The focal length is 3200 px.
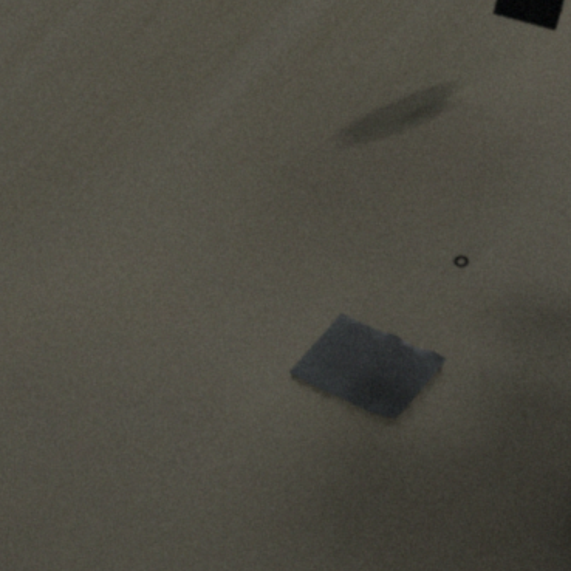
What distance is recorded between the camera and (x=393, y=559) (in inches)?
50.87

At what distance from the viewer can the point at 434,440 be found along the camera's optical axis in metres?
1.335

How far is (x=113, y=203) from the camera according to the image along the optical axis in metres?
1.409

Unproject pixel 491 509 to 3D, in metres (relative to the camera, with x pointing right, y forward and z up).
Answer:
(0.085, 1.313, -0.092)

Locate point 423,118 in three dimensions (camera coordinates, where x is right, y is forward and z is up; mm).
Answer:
(63, 1459, 76)

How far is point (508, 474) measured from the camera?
1326 mm

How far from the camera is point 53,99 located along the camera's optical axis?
1.448m

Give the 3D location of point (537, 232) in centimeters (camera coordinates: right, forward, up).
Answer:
(11.2, 141.8, 2.3)

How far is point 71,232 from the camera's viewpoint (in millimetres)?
1396

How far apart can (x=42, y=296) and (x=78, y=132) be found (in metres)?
0.099

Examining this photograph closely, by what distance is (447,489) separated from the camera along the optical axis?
131.8 centimetres

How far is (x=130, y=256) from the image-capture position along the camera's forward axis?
1.389 meters

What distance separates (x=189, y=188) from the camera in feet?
4.655

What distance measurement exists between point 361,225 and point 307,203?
2.6 centimetres
